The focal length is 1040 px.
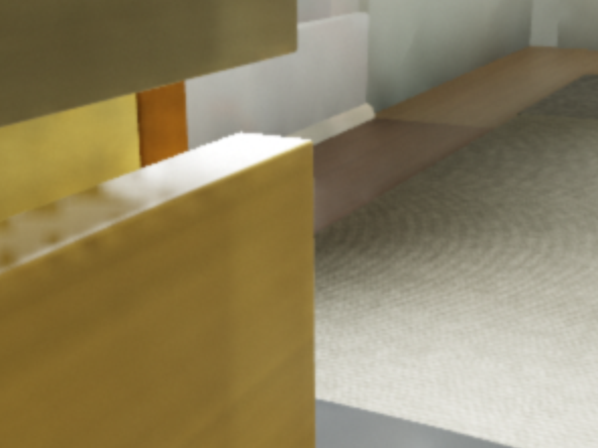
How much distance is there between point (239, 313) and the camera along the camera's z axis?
185 millimetres

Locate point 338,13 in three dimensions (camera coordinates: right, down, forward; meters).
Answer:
(0.056, -0.300, 1.477)

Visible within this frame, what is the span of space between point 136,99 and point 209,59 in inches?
1.29

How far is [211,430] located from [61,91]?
71 millimetres

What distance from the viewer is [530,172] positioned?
1.20 meters

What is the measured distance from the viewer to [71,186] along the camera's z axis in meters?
0.18

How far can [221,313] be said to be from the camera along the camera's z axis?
179 millimetres

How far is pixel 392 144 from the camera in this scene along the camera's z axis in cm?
138.9

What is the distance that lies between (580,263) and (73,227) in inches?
31.00

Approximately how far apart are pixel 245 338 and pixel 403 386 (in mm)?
481

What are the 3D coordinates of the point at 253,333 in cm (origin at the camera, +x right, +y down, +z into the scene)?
(-0.8, 2.0, 19.1)

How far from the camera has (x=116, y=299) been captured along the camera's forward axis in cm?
14.9

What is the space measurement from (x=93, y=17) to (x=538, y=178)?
1.07 metres

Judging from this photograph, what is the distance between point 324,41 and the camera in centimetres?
140.7

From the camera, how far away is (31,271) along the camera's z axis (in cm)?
13.1

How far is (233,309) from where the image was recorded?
183mm

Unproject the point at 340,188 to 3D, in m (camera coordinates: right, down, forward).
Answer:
(0.046, -0.040, 1.165)
